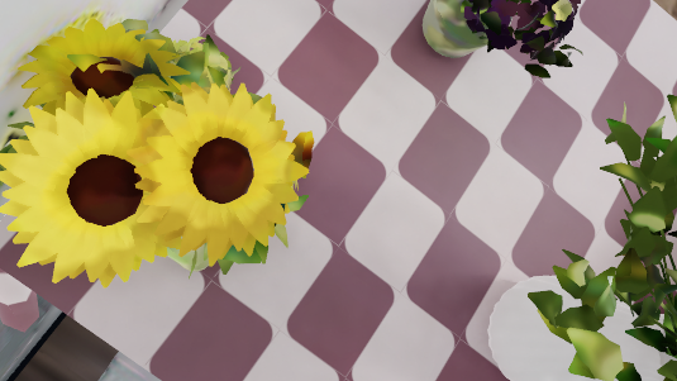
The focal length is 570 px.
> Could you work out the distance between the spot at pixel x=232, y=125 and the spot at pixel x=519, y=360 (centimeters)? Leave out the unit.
29.5
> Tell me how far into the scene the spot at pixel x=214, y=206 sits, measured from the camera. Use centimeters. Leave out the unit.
37.1
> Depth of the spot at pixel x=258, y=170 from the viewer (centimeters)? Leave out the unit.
38.9
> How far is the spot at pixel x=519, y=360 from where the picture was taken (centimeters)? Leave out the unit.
46.5
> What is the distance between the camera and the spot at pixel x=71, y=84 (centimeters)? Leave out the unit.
38.0
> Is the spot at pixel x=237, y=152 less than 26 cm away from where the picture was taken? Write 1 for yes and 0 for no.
0
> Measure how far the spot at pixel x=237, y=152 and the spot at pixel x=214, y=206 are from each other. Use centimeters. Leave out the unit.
3.8
